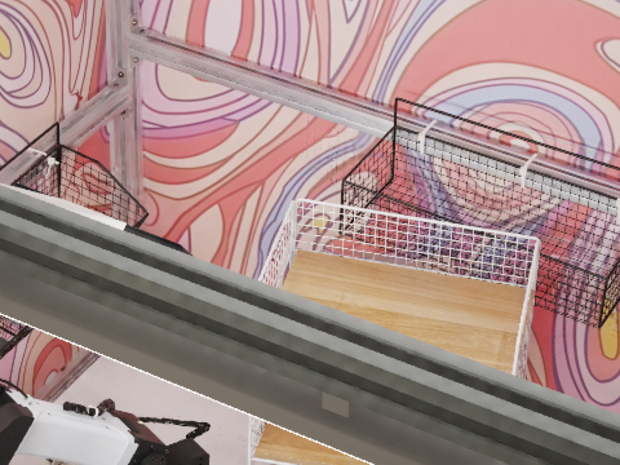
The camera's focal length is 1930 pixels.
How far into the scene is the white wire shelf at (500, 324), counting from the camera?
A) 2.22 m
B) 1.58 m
A) 2.22 m

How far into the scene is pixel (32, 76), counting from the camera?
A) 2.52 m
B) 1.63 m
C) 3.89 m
A) 2.52 m

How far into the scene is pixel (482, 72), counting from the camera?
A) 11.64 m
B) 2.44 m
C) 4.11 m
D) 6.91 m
B) 2.44 m

